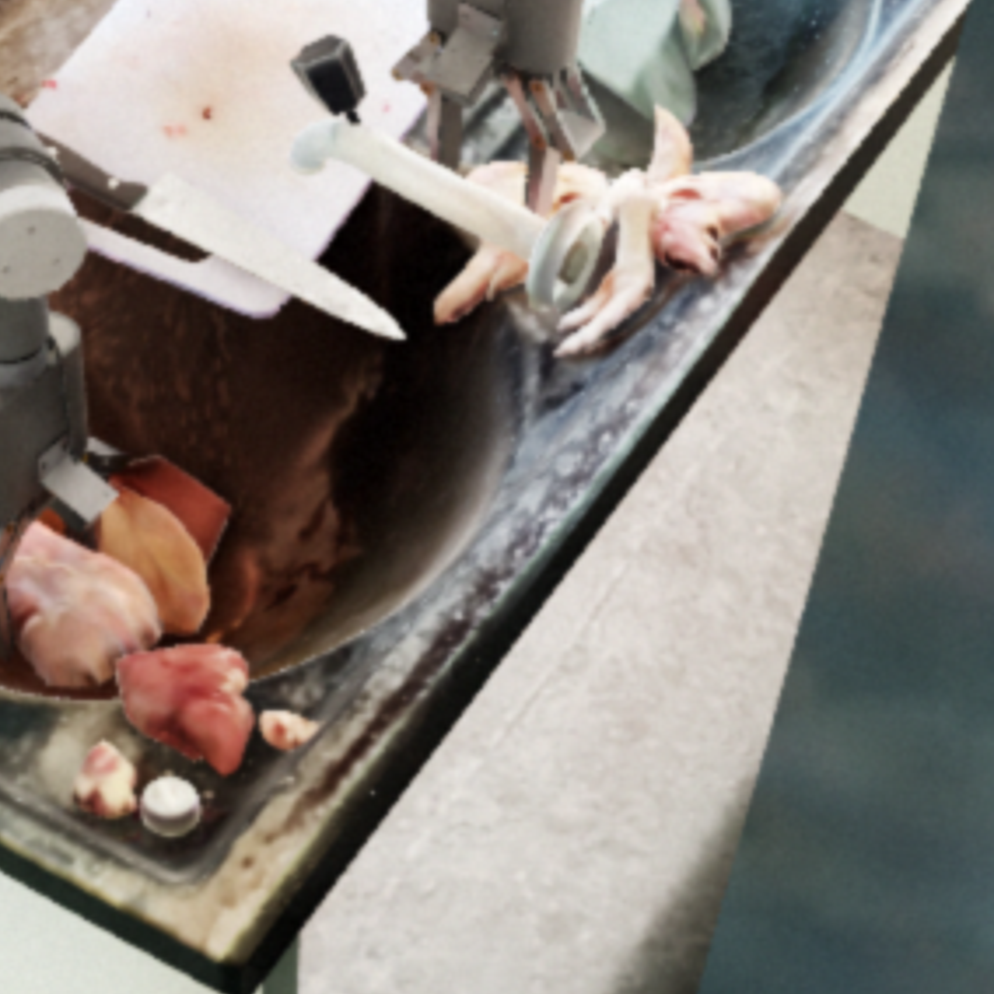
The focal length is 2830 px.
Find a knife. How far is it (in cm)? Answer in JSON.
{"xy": [232, 246], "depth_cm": 165.3}
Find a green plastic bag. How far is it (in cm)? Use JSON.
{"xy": [617, 33], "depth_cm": 184.9}
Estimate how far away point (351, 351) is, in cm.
176.5
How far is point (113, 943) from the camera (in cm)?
145.1
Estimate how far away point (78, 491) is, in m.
1.56
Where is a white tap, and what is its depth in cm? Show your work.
Location: (558, 281)
Edge pixels: (322, 119), (591, 273)
Size in pixels = sqrt((591 - 322)^2 + (273 - 119)^2) = 310 px
True size: about 15.4 cm
Distance = focal length * true size / size in pixels = 2830 * 15.4 / 310 = 140.6 cm
